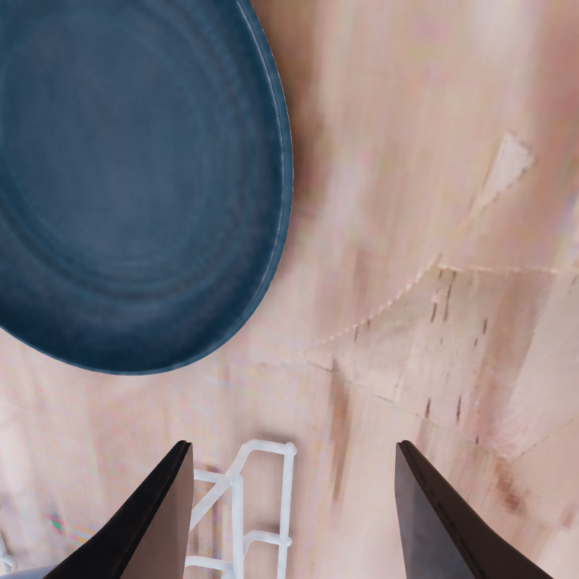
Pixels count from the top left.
- I need the depth offset of pixel (267, 343) relative to pixel (563, 1), please. Reply in plain English.
- Depth difference is 8.3 centimeters.
- What's the straight distance from the white wire dish rack @ (231, 479) over to pixel (363, 131)? Reply in plain English.
- Close to 16.5 centimeters.
- Which has more distance from the camera: pixel (338, 97) or the white wire dish rack @ (231, 479)? Reply in plain English.
- Probably the white wire dish rack @ (231, 479).
- Check if pixel (363, 131) is closer to camera than pixel (99, 240). Yes or no?
- yes
- Distance of pixel (533, 306) from the lens? Reply in plain English.
- Roughly 17.2 centimeters.
- Estimate depth: pixel (415, 163). Reply in plain English.
- Somewhere near 16.4 centimeters.
